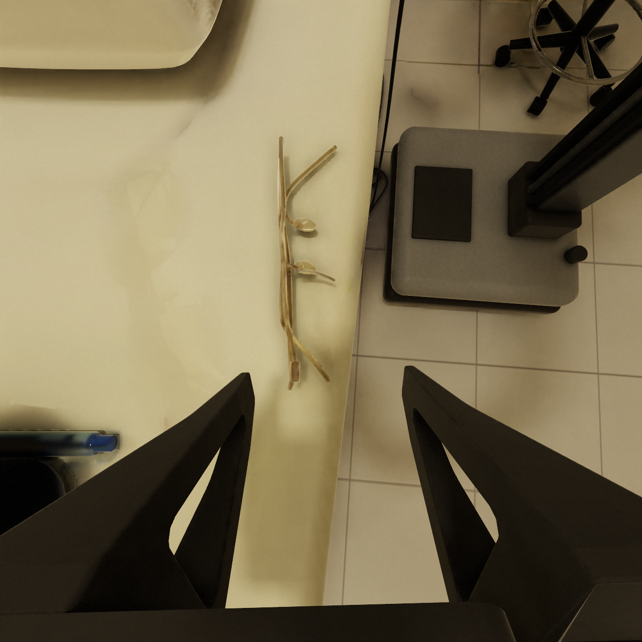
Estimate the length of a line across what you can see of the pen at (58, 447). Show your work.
Actual size ≈ 1.2 cm
Edge pixels: (58, 431), (58, 456)
Size in the image = 456 − 431 = 25 px
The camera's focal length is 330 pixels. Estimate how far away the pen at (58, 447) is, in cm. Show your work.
Distance from the camera = focal length × actual size ÷ size in the image = 330 × 1.2 ÷ 25 = 15.8 cm
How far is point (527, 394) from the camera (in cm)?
95.5
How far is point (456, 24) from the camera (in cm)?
112.8
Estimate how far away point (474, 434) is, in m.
0.07
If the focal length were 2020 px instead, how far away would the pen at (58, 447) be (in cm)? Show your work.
Distance from the camera = focal length × actual size ÷ size in the image = 2020 × 1.2 ÷ 25 = 97.0 cm
